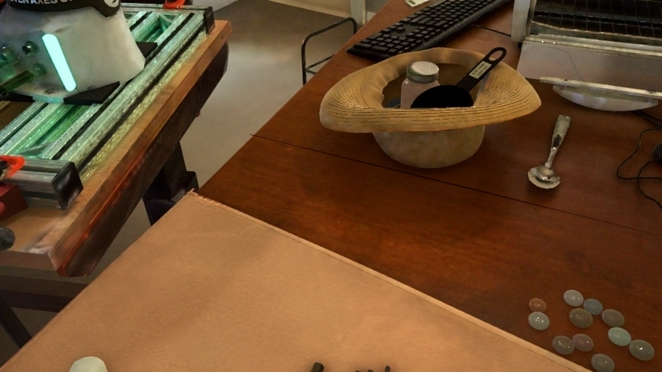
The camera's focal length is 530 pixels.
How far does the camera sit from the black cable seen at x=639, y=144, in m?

Approximately 0.720 m.

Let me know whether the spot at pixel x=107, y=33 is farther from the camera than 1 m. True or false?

false

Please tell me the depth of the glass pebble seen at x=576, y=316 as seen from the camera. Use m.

That's 0.518 m.

